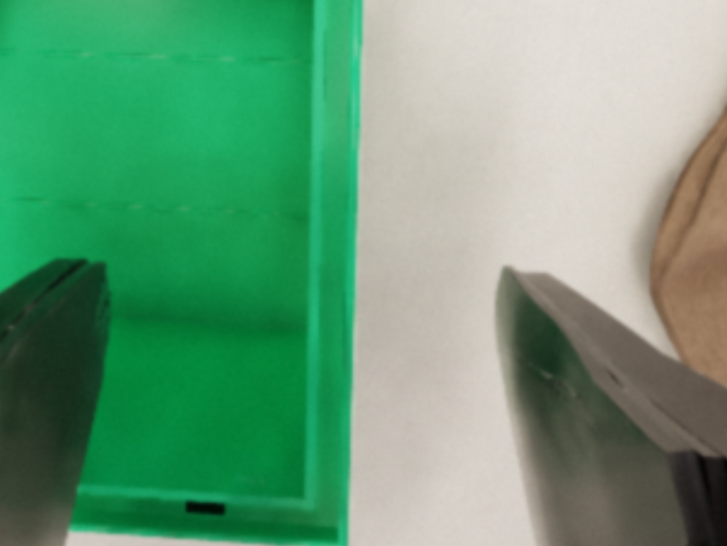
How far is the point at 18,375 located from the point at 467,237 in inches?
8.02

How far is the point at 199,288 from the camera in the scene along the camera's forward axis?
0.806 ft

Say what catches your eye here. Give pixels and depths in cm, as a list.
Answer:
- brown socks (684, 206): 27.8 cm

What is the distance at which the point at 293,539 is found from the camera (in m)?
0.178

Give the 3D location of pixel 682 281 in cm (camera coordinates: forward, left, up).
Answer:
(29.2, -9.3, -0.2)

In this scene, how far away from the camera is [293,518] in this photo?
0.598 feet

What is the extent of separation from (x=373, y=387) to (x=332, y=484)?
0.139 meters

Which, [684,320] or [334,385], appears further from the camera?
[684,320]

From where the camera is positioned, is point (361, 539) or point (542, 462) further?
point (361, 539)

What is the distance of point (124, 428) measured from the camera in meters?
0.197

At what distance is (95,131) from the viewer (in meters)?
0.235

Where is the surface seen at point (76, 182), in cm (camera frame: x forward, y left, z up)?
(23.9, 7.3, 2.3)

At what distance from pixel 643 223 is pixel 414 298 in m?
0.073

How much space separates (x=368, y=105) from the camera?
29.1 centimetres

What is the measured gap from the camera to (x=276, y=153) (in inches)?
9.24

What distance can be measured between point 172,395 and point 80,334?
77mm

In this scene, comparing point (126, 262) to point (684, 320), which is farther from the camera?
point (684, 320)

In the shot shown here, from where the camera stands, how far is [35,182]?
0.787 ft
